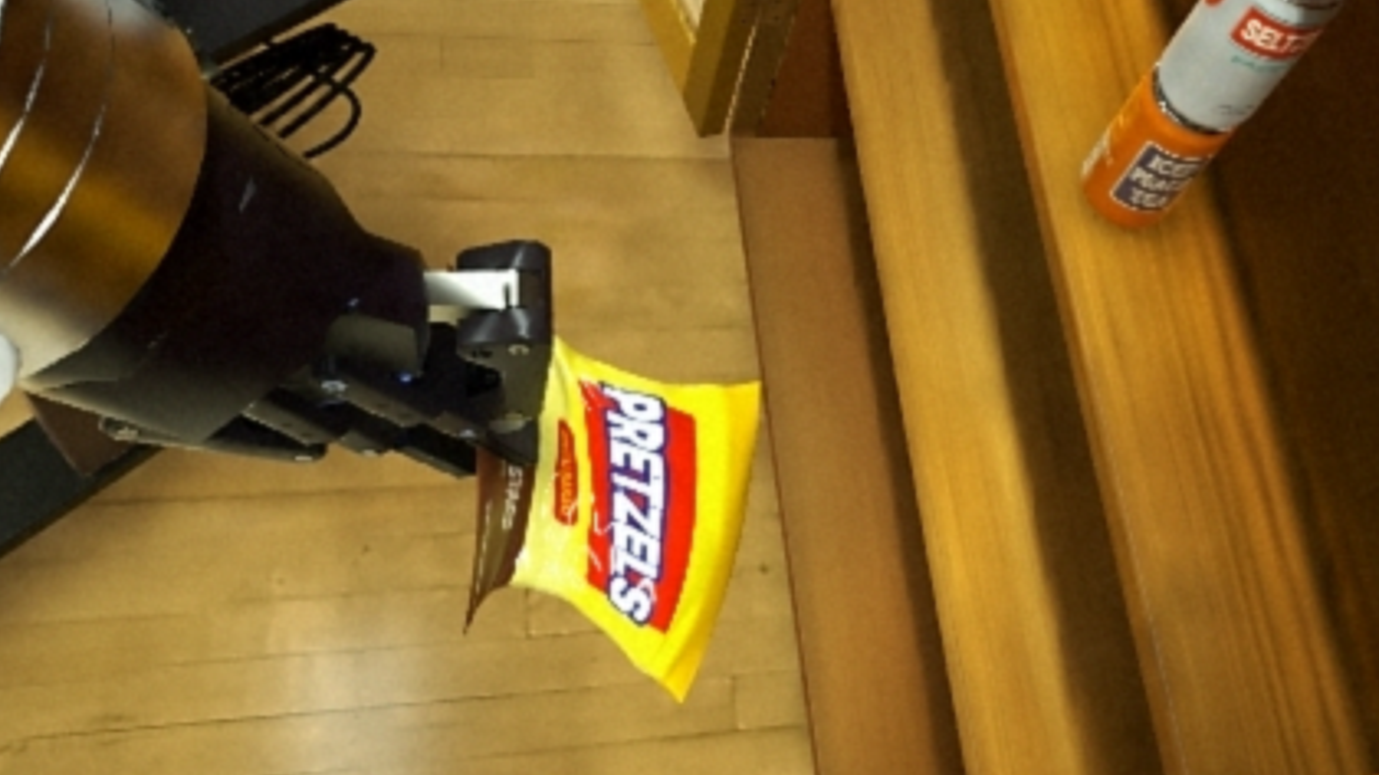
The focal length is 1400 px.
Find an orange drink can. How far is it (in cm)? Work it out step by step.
Location: (1163, 146)
Opposite edges: (1110, 124), (1188, 186)
Size in the image = √((1188 - 1110)² + (186 - 124)²) = 100 px
Actual size ≈ 5.6 cm
Distance from the camera = focal length · actual size / size in the image = 1400 · 5.6 / 100 = 78.4 cm
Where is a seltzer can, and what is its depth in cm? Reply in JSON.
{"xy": [1252, 11], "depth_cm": 67.1}
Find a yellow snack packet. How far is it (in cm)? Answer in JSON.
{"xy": [628, 513], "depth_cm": 44.8}
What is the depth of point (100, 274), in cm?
25.2
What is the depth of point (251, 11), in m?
0.80
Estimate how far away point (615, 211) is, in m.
1.65
